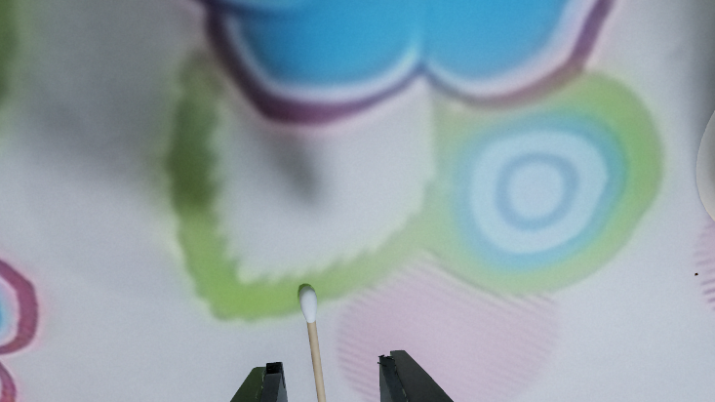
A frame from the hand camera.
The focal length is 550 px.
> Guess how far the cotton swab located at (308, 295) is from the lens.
0.124 m
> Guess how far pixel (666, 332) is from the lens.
0.144 m
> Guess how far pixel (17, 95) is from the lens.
0.098 m
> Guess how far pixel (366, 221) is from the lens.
0.119 m
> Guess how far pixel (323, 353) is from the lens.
0.137 m
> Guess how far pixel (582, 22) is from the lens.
0.103 m
